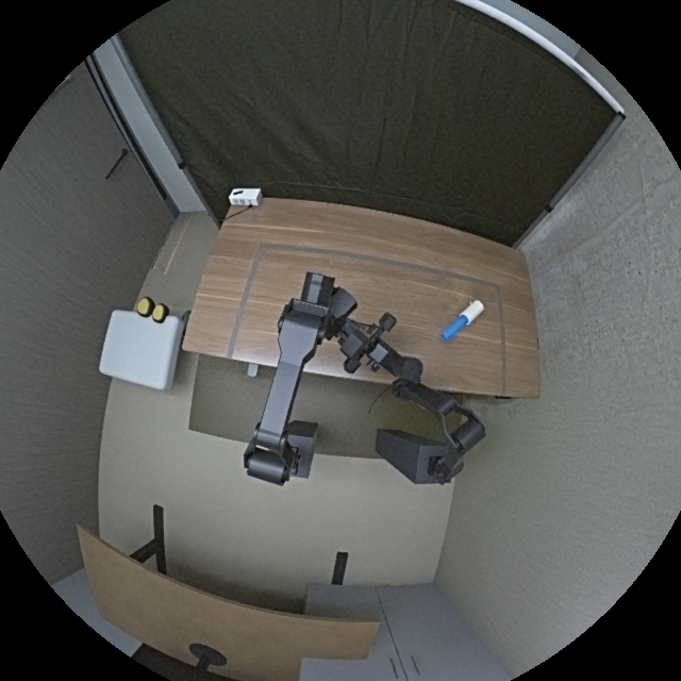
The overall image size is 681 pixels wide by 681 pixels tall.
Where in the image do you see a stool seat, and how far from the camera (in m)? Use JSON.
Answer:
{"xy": [155, 333], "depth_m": 1.161}

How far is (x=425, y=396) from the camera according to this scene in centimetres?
58.5

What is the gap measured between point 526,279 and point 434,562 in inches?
74.28

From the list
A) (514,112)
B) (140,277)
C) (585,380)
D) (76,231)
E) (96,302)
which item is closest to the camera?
(514,112)

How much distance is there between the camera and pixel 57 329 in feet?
2.942

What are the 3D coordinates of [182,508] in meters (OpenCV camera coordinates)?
(-1.068, 1.133, 1.291)

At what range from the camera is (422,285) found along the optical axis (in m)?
0.956

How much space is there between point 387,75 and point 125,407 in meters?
2.321

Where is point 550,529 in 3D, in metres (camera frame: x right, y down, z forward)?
(0.813, 0.730, 0.587)

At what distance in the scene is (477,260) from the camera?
1.011 meters

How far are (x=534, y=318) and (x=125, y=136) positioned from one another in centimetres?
257.2

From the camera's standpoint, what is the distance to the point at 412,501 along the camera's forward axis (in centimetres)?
141.3

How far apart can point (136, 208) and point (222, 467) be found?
1.904m

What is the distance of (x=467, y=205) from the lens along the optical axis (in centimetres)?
92.9

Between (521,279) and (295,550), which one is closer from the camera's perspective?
(521,279)

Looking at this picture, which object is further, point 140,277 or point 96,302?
point 140,277

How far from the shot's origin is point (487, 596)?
70.8 cm

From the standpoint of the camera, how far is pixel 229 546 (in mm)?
1252
